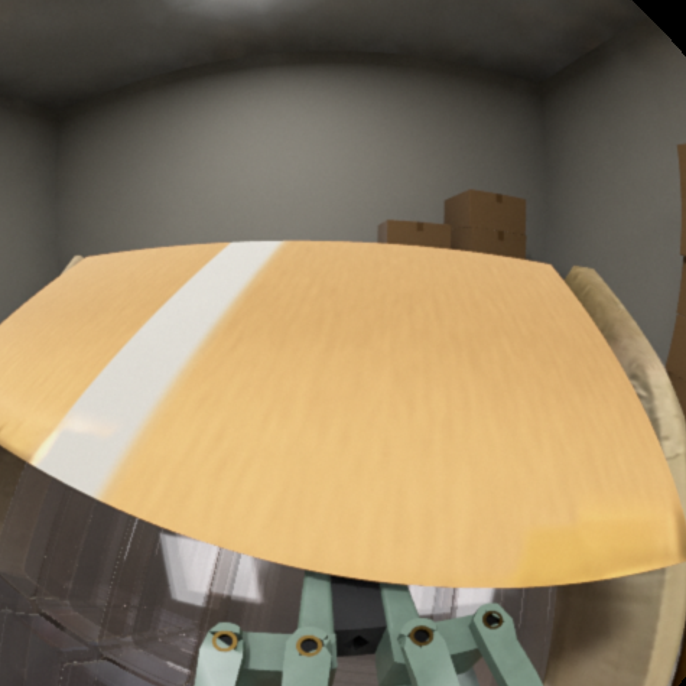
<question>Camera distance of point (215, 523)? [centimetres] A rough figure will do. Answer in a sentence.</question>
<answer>The depth of point (215, 523) is 9 centimetres.</answer>
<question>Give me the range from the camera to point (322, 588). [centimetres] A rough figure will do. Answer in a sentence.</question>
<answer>From the lens, point (322, 588) is about 7 centimetres away.</answer>
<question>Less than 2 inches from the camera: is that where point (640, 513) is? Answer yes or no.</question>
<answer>No</answer>
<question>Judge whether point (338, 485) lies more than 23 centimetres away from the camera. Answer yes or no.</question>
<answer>No</answer>
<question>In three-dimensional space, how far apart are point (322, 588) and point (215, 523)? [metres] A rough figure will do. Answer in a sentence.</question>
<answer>As the crow flies, point (322, 588) to point (215, 523) is 0.04 metres.</answer>
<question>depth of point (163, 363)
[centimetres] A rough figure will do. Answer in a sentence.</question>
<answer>From where the picture was taken, point (163, 363) is about 14 centimetres away.</answer>
